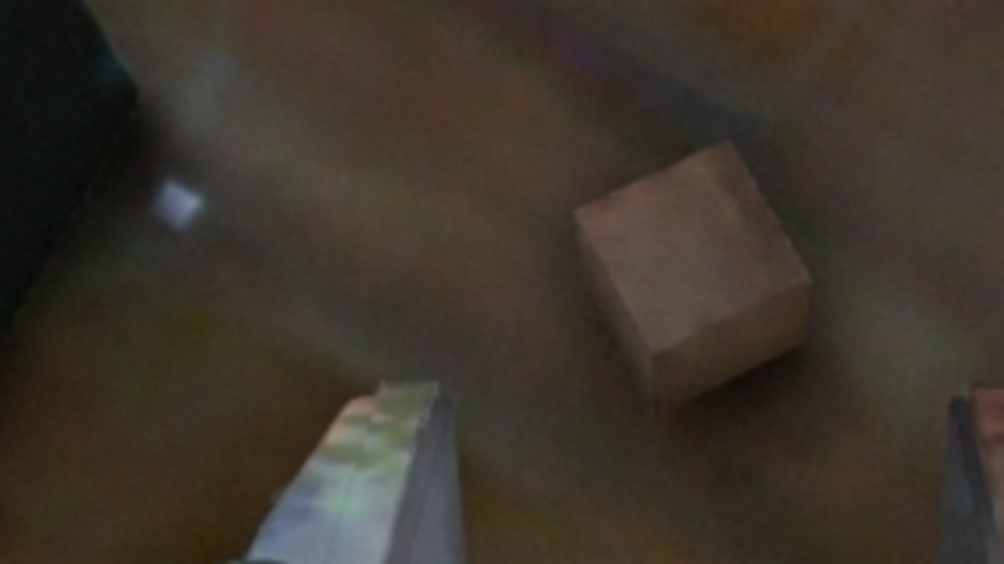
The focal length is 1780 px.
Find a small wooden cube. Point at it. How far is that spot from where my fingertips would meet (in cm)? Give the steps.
Where the fingertips would meet: at (702, 450), depth ≈ 16.8 cm
Small wooden cube: at (708, 225), depth ≈ 19.5 cm
Forward = object depth - fingertip depth = 19.5 - 16.8 = 2.7 cm
Right of the fingertips ≈ 0.0 cm
Down from the fingertips ≈ -2.4 cm
Total distance = √(forward² + right² + down²) = √(2.7² + 0.0² + (-2.4)²) = 3.6 cm
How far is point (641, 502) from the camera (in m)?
0.206
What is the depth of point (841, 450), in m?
0.208
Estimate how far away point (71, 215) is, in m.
0.216
